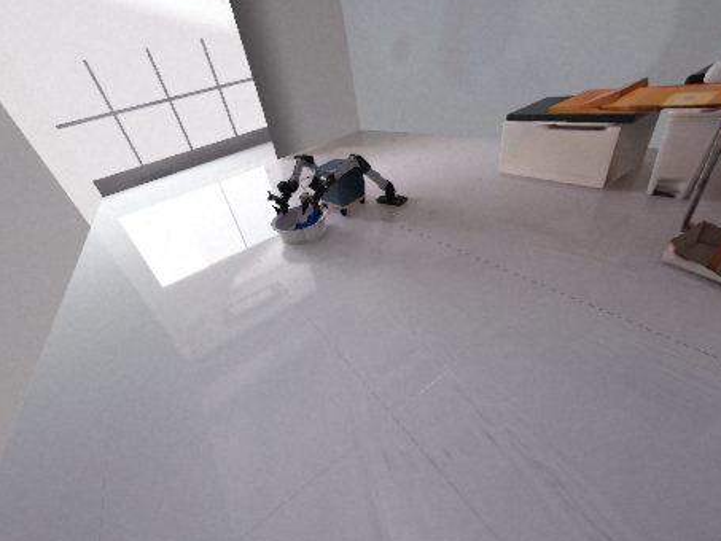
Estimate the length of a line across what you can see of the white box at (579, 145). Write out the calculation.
Actual size ≈ 34.3 cm
Edge pixels: (578, 122), (581, 184)
Size in pixels = √((581 − 578)² + (184 − 122)²) = 62 px
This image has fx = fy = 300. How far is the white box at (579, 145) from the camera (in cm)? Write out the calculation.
Depth = focal length × actual size ÷ size in pixels = 300 × 34.3 ÷ 62 = 166.0 cm
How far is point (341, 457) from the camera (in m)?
0.81
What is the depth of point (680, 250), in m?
1.15
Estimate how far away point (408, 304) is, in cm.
123.3
